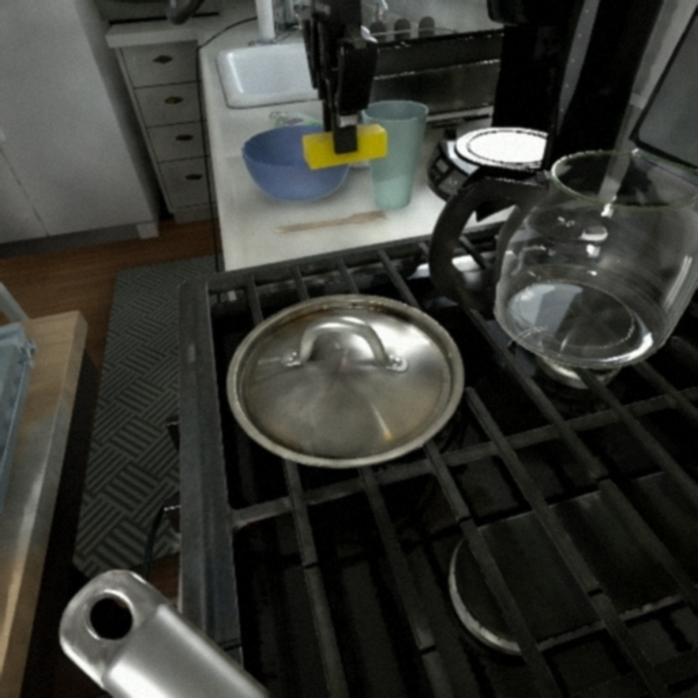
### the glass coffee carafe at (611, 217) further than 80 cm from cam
No.

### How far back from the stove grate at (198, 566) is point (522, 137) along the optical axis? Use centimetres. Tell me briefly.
43.7 cm farther.

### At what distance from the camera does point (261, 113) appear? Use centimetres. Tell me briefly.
Roughly 103.8 cm from the viewpoint.

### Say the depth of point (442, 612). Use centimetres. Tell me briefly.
Around 31.2 cm.

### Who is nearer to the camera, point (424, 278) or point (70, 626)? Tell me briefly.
Going with point (70, 626).

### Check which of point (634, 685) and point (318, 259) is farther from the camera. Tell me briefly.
Point (318, 259) is deeper.

